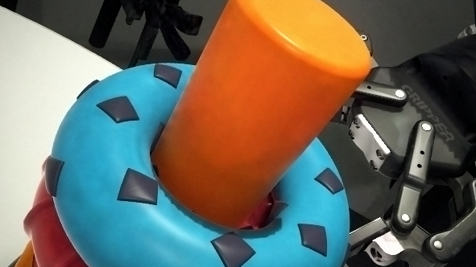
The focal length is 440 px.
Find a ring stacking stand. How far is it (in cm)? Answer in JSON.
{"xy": [266, 67], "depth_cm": 9.9}
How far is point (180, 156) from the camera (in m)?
0.121
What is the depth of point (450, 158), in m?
0.243
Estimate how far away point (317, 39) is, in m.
0.103
